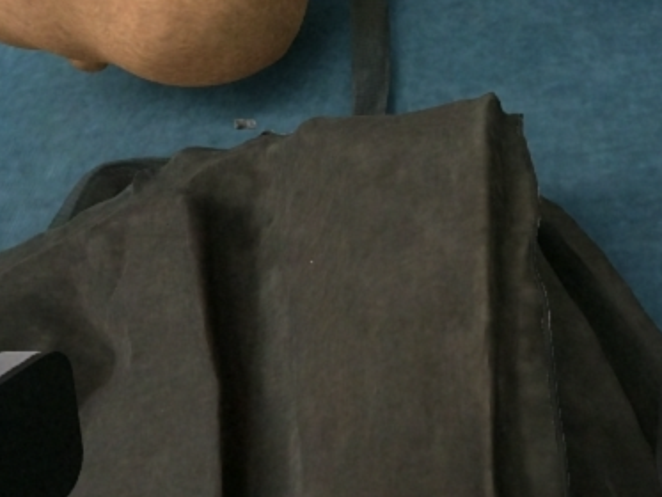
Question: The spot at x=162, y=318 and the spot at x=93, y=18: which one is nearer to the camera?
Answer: The spot at x=162, y=318.

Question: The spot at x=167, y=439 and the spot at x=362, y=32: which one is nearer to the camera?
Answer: The spot at x=167, y=439.

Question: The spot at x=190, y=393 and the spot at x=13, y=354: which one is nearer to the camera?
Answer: The spot at x=13, y=354.

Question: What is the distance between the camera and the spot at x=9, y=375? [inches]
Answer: 3.4 inches.

